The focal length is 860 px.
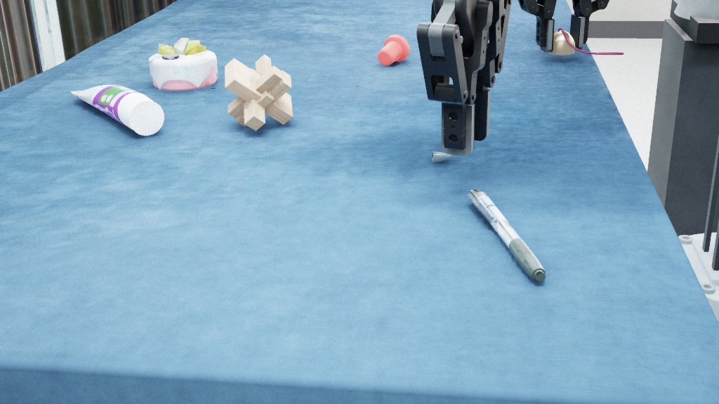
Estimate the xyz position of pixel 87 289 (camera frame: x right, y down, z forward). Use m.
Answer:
(-0.159, 0.051, 0.504)

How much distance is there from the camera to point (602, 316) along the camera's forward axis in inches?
18.21

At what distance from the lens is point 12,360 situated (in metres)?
0.436

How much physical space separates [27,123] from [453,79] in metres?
0.450

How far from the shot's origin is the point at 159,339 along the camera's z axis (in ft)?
1.482

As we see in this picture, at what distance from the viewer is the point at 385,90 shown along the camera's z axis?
88.7cm

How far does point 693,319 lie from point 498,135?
319 millimetres

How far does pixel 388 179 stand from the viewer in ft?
2.150

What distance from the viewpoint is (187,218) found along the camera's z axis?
1.957ft

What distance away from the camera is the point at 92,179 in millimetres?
671

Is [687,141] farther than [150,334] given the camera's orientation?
Yes

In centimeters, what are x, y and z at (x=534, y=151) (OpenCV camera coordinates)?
(14.3, -4.1, 70.6)

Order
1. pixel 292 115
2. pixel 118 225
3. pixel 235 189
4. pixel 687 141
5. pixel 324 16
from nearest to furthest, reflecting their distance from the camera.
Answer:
pixel 118 225
pixel 235 189
pixel 292 115
pixel 687 141
pixel 324 16

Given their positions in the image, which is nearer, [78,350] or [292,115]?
[78,350]

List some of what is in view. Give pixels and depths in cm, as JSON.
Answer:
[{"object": "wooden cross shaped puzzle", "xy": [273, 95], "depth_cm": 75.9}, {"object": "golden bell", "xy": [561, 45], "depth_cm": 97.2}, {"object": "tube", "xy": [99, 97], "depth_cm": 81.2}, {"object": "small stopper shaped toy", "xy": [385, 55], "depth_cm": 97.3}]

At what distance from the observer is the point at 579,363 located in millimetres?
422

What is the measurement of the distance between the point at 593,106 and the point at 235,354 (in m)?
0.504

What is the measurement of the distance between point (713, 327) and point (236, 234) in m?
0.295
